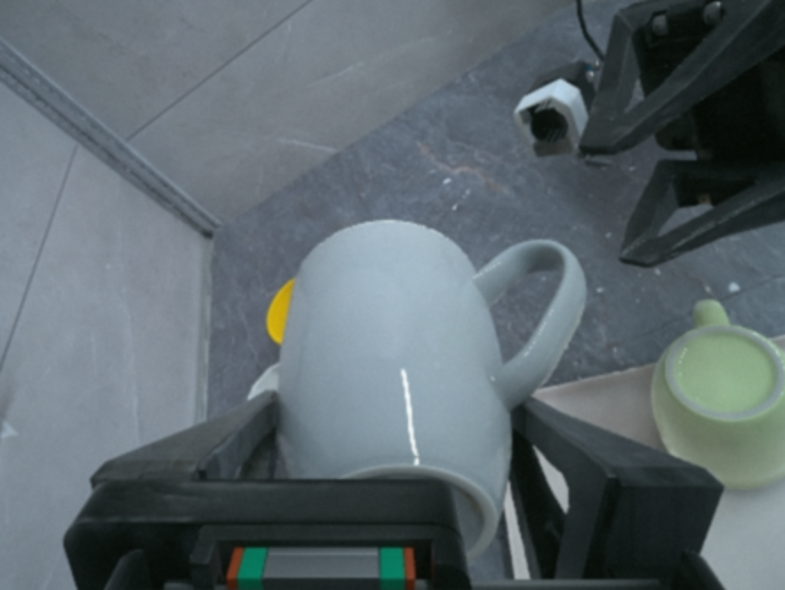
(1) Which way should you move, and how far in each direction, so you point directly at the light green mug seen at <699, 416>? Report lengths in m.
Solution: Right 0.17 m, down 0.06 m
